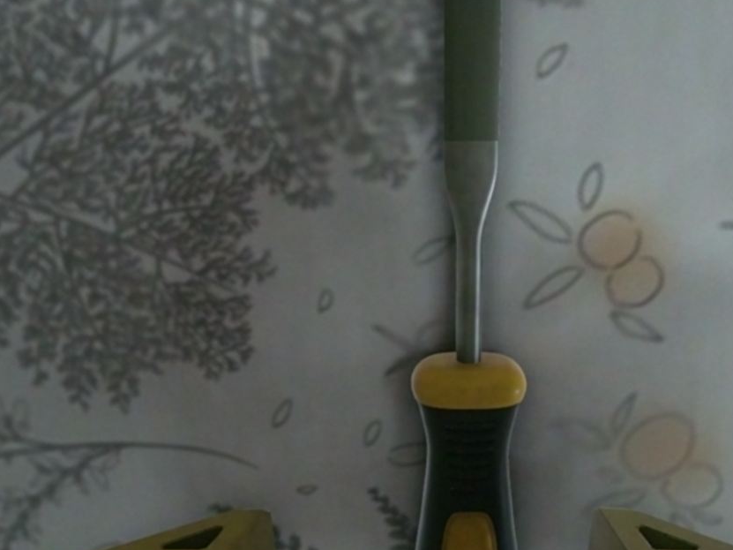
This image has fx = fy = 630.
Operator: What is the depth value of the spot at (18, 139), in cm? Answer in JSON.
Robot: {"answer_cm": 10.2}
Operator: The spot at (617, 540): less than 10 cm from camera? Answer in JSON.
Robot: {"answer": true}
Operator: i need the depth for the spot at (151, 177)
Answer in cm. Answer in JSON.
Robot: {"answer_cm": 10.1}
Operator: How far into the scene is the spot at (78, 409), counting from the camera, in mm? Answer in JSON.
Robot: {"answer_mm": 114}
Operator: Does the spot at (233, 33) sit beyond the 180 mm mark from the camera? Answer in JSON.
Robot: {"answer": false}
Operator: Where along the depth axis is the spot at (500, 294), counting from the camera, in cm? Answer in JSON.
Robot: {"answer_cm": 9.9}
